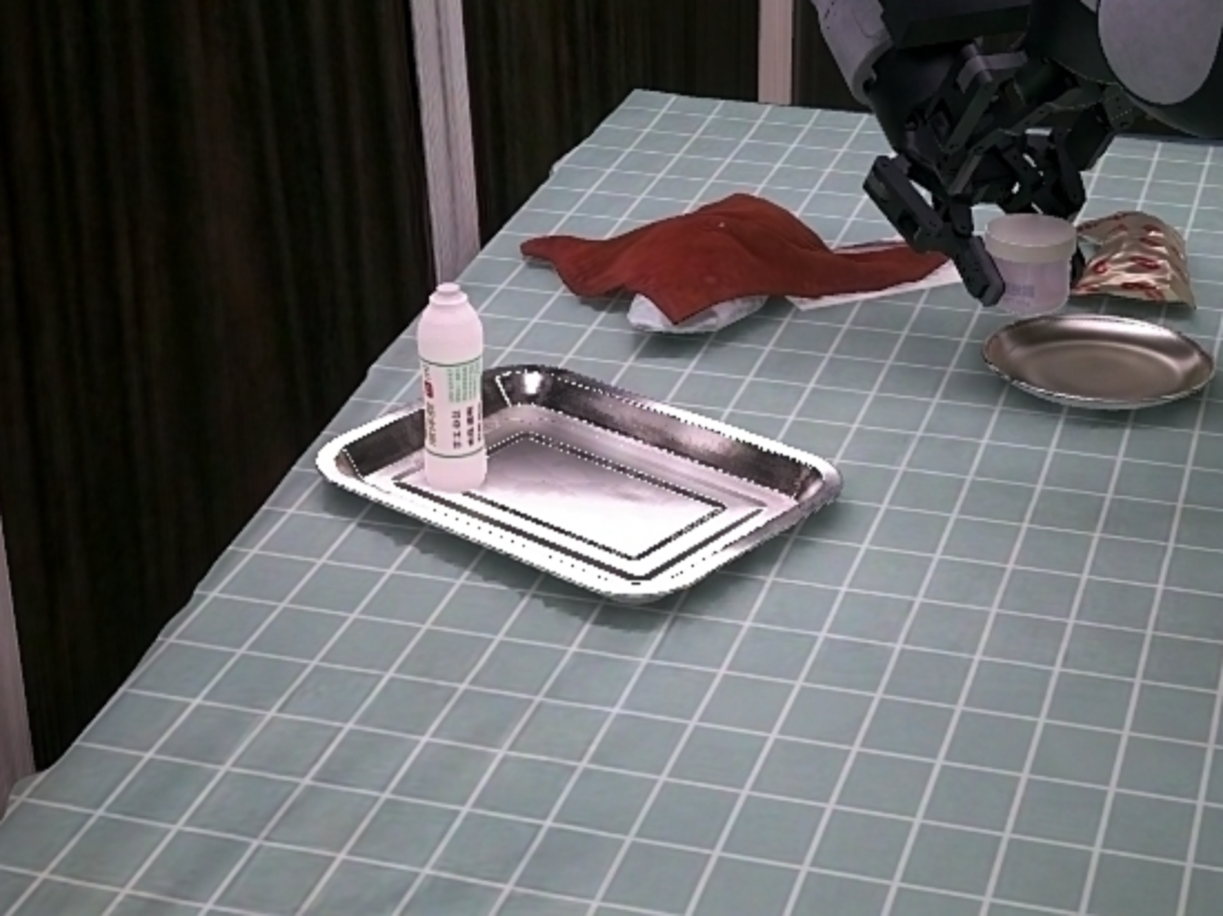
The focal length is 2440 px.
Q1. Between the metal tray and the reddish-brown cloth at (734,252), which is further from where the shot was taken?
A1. The reddish-brown cloth.

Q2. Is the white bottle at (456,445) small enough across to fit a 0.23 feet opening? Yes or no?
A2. Yes.

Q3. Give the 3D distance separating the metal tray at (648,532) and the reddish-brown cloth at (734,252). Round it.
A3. 1 foot.

